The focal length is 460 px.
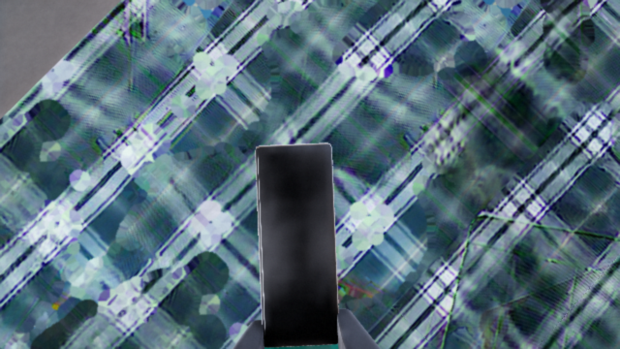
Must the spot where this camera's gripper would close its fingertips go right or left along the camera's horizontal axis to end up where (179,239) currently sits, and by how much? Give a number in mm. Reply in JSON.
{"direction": "left", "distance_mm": 43}

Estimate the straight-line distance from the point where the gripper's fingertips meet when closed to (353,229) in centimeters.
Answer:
5.7

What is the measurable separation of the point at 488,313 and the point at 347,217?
0.060 m

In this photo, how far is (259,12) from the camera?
16.4cm

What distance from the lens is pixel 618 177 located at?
165 mm

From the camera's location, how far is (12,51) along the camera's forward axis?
0.924 ft

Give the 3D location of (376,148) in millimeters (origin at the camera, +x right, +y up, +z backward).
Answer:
(24, 9, -163)

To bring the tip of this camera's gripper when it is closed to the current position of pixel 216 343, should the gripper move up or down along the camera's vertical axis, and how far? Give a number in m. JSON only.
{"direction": "down", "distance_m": 0.019}

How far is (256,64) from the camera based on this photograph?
16.3 centimetres

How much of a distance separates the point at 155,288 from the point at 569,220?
0.484 ft

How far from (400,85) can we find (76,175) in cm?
11.8

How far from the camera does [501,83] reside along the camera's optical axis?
0.166m

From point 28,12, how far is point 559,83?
281mm

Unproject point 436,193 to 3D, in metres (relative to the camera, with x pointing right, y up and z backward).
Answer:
(0.045, -0.007, -0.163)

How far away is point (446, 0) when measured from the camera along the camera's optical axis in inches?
6.55

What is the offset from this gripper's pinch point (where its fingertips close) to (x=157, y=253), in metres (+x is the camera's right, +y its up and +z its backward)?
(-0.051, 0.012, -0.048)

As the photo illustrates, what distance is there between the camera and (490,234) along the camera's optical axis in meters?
0.163

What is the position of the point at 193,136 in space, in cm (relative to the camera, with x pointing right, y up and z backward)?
(-4.1, 1.3, -16.1)

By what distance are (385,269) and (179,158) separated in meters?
0.082

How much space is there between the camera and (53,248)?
15.8 cm

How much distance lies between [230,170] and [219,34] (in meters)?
0.048

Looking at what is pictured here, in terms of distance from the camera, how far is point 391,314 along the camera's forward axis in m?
0.161
